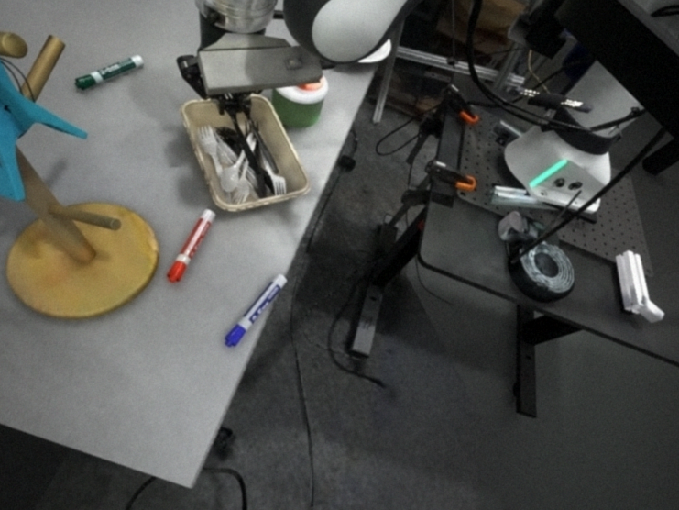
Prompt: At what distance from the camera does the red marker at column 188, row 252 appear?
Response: 49 cm

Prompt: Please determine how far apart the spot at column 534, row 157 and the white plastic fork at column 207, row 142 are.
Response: 60 cm

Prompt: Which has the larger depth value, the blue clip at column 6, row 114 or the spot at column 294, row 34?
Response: the spot at column 294, row 34

